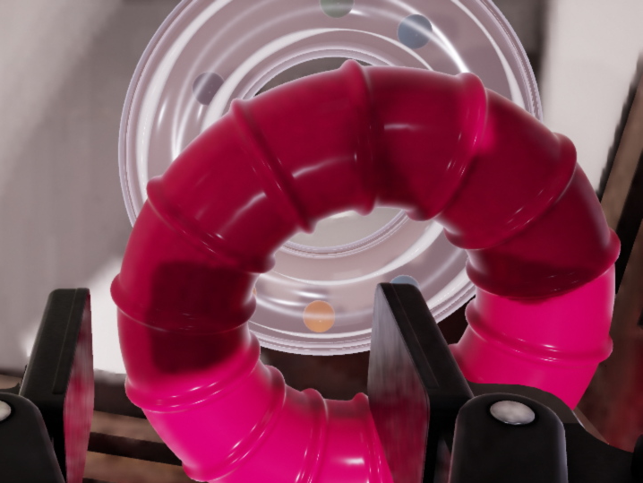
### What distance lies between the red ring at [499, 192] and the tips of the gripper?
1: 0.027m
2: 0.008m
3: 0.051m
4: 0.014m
3

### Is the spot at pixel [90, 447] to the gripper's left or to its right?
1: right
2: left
2

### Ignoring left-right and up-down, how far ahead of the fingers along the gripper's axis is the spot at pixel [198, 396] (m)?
0.012m

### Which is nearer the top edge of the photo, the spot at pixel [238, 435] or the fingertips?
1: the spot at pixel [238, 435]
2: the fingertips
2

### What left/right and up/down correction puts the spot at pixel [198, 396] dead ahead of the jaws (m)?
Left: 0.005m, down: 0.019m

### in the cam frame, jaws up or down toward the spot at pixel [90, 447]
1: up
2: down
2

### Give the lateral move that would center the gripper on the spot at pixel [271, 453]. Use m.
Right: 0.009m

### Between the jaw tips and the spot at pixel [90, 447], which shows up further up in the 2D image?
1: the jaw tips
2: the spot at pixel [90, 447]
1

